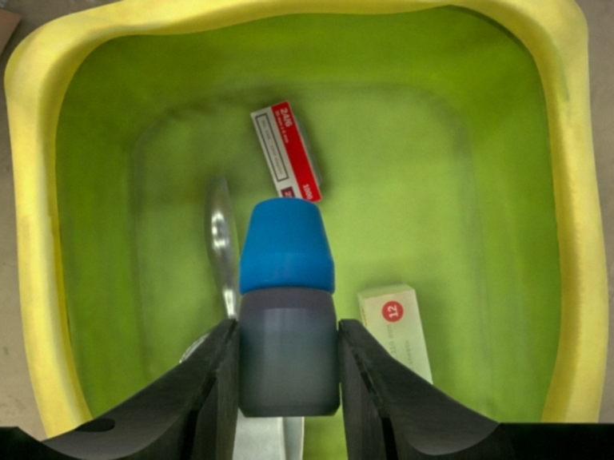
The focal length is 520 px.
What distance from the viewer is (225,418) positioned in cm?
12.0

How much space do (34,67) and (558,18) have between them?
19.6 cm

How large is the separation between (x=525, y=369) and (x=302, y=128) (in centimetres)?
20.9

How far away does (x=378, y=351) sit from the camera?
11.7cm

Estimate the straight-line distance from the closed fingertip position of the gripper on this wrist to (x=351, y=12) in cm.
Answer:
13.7

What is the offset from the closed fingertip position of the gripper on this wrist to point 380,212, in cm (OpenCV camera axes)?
(5.6, -3.7, 21.6)

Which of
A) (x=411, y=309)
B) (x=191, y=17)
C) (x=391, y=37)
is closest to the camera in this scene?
(x=191, y=17)

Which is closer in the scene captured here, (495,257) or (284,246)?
(284,246)

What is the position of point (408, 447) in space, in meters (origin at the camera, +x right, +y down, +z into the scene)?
(0.014, 0.029, 0.070)

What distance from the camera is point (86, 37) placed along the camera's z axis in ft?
0.642

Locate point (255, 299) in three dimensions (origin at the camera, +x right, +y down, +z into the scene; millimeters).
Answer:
(-14, 19, 139)

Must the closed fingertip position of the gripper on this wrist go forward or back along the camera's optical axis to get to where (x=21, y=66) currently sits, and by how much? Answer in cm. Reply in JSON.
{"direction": "forward", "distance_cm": 4.6}

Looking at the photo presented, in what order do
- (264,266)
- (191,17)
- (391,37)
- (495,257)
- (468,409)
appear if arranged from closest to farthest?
(468,409), (264,266), (191,17), (391,37), (495,257)

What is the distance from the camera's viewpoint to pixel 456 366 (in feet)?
1.206

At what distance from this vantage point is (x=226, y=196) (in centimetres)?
32.3

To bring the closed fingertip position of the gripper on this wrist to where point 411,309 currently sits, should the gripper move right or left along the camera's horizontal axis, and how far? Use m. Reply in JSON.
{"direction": "right", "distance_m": 0.070}

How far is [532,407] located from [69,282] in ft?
0.917

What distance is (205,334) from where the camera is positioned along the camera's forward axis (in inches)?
12.69

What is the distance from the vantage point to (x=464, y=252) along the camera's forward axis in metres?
0.364

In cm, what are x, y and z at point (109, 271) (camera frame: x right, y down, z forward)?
(-12.3, 2.6, 32.2)

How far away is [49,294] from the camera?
0.211 metres

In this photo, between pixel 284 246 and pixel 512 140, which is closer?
pixel 284 246

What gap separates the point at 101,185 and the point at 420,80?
0.705 feet

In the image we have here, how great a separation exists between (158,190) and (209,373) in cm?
26.8

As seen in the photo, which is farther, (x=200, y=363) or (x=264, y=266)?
(x=264, y=266)

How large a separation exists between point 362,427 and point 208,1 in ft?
0.575

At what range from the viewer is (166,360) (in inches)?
14.27
